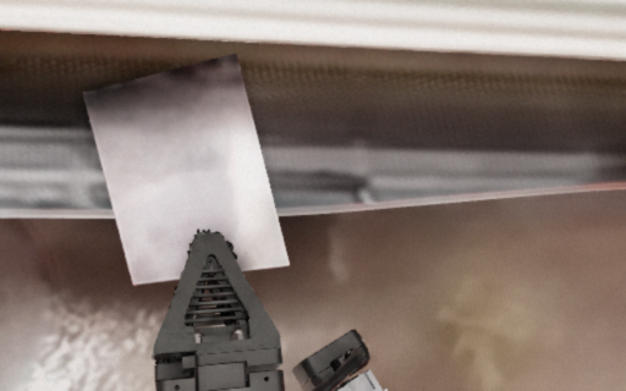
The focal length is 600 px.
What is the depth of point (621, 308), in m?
0.868
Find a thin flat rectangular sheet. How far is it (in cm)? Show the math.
Location: (187, 139)
Edges: (110, 197), (264, 158)
Size in pixels = √((264 - 110)² + (197 - 158)²) = 159 px
Actual size ≈ 10.0 cm
Distance = focal length · actual size / size in pixels = 600 · 10.0 / 159 = 37.7 cm
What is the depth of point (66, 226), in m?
0.739
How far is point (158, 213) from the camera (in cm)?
37.5
